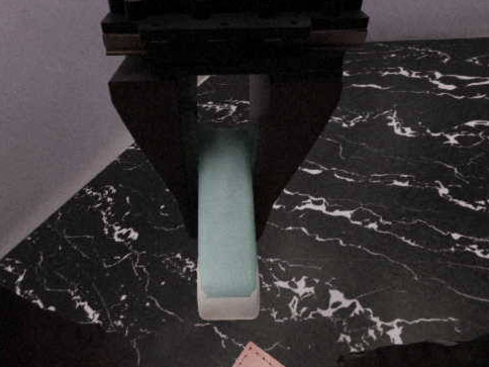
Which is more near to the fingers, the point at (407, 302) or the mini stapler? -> the mini stapler
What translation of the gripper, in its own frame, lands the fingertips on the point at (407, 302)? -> right: 0.157 m / down: 0.119 m / forward: 0.194 m
